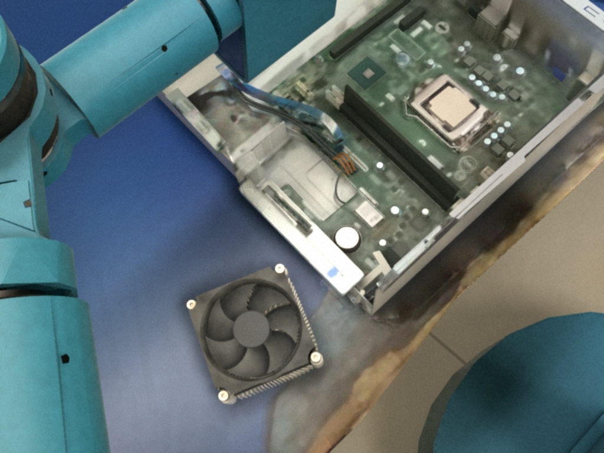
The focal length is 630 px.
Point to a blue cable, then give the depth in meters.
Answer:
(262, 96), 0.527 meters

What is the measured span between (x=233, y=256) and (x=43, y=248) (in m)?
0.29

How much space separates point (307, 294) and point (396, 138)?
15.0 cm

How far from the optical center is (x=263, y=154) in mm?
565

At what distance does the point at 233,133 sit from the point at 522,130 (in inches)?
9.93

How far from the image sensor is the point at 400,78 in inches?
22.63

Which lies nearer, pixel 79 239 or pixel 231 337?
pixel 231 337

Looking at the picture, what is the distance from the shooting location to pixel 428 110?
0.56m

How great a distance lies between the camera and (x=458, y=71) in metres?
0.57

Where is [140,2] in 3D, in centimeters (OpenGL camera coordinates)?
(-8.8, 12.2, -34.5)

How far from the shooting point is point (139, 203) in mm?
567

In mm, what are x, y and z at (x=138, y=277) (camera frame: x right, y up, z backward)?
(-141, -44, -545)

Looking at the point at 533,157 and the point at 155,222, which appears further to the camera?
the point at 155,222

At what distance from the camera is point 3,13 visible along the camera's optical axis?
2.108 feet

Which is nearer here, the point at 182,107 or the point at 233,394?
the point at 233,394

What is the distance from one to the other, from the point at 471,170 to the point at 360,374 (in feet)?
0.64

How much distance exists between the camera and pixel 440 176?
0.50 m

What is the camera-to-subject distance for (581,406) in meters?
1.00
